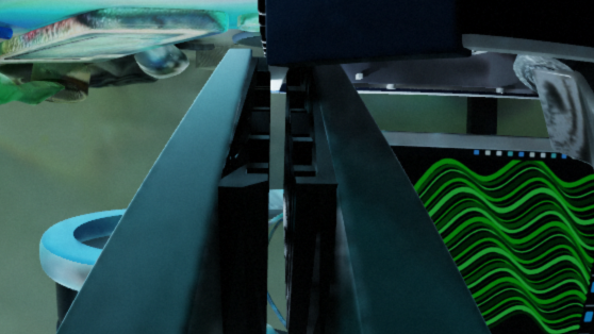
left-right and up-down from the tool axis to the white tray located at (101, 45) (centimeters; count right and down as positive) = [-15.1, 5.1]
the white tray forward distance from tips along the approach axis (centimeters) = 27.0
